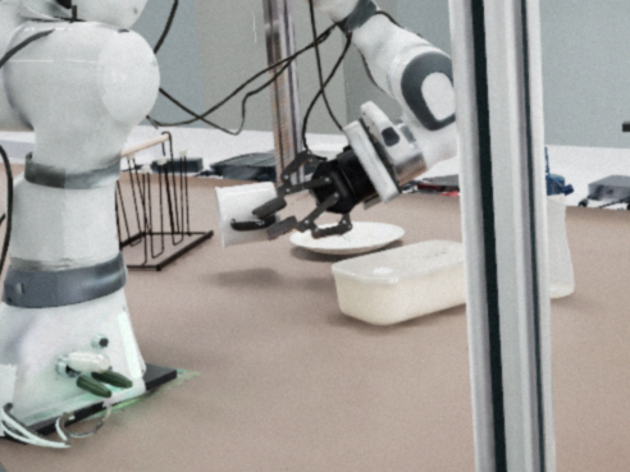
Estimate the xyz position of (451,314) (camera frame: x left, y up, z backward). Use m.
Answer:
(-0.175, -0.100, -1.414)

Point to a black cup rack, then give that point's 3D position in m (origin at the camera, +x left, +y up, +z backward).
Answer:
[159, 255], at (0.247, -0.031, -1.815)

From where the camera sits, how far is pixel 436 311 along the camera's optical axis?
143.0 centimetres

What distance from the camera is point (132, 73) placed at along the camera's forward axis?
1111 millimetres

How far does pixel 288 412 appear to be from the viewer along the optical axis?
1.131m

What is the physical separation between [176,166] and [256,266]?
3.432 ft

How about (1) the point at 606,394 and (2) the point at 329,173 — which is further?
(2) the point at 329,173

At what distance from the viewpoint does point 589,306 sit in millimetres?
1401

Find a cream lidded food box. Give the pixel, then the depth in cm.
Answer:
(412,294), 138.9 cm

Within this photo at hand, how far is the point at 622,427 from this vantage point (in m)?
1.024

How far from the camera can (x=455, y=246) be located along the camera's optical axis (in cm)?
149.3

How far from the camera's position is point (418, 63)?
1540 mm

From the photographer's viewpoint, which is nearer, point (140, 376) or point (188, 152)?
point (140, 376)

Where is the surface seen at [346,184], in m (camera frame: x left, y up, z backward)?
(-0.046, 0.074, -1.610)

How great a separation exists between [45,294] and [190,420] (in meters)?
0.198

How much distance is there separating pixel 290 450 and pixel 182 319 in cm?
47.9

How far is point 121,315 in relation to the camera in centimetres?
120.3

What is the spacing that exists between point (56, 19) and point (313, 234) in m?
0.544

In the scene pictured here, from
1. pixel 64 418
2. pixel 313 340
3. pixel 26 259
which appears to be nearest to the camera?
pixel 64 418
